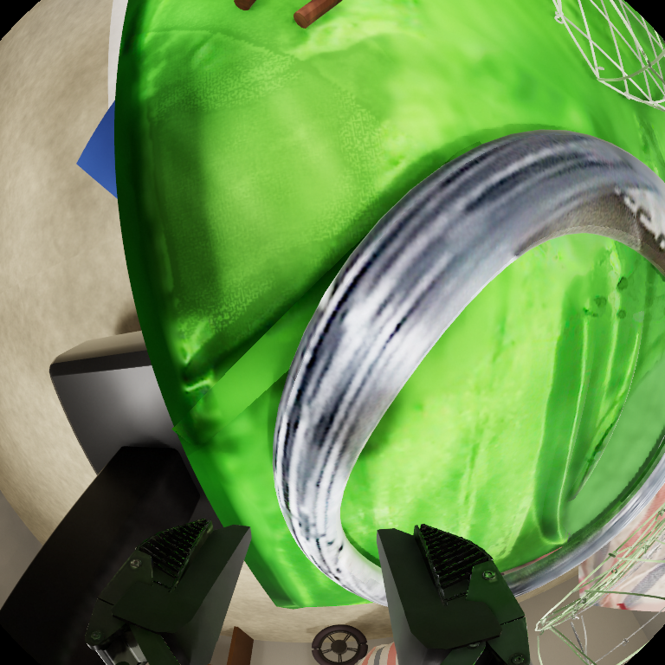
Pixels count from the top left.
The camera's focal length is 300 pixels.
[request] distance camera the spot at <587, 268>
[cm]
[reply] 13.8
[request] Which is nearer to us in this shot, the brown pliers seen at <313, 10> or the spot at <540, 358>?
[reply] brown pliers seen at <313, 10>
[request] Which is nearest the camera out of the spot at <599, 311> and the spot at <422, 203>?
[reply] spot at <422, 203>
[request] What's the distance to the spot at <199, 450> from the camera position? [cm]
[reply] 17.1
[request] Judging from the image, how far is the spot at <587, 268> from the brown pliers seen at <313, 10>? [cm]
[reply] 20.9
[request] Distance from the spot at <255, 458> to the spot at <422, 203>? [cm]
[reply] 16.4
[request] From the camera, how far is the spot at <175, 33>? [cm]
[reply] 9.6
